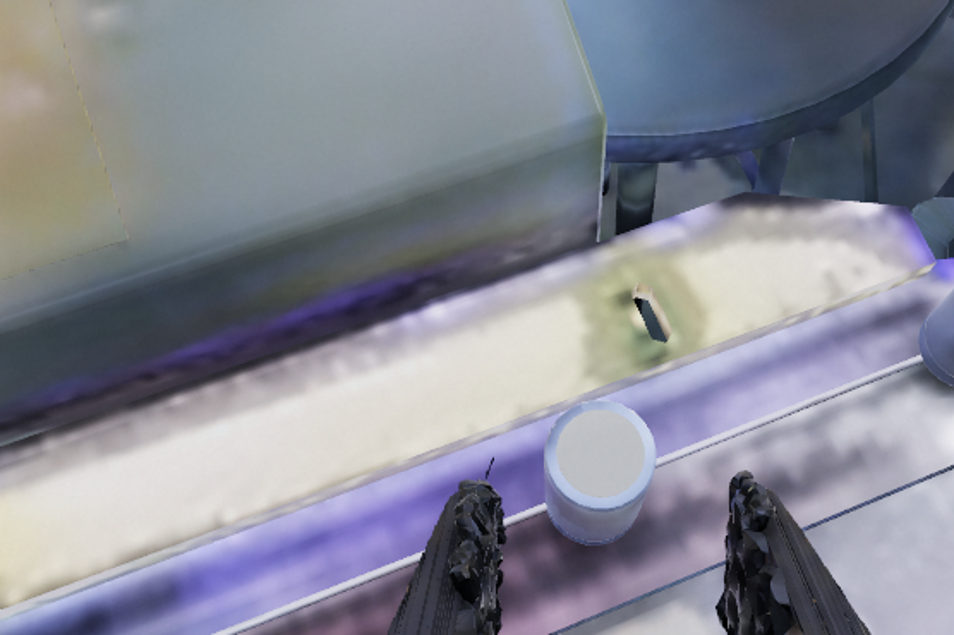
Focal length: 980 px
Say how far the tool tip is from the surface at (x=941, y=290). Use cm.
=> ~7.3 centimeters
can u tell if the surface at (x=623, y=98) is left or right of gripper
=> Right
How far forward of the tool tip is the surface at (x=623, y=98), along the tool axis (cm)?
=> ~29.9 centimeters
